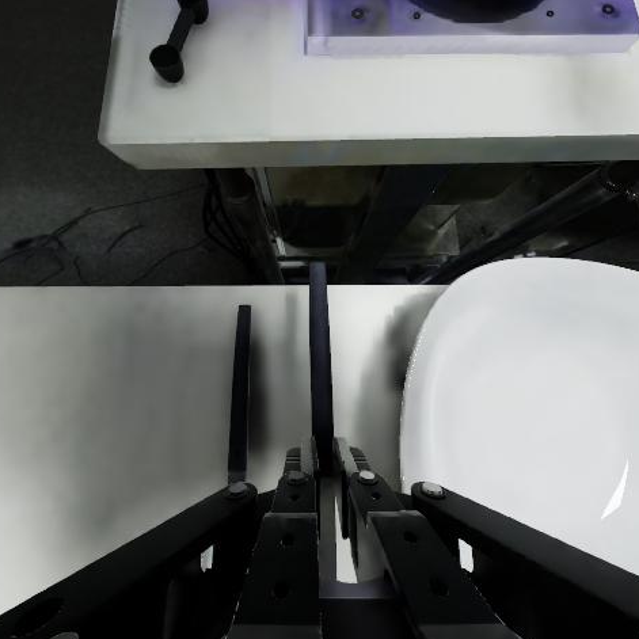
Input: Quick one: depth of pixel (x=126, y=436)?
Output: approx. 0.146 meters
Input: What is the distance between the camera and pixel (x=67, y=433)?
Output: approx. 0.144 meters
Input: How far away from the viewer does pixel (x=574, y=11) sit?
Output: approx. 0.193 meters
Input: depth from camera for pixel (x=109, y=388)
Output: approx. 0.151 meters
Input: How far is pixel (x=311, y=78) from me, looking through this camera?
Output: approx. 0.182 meters
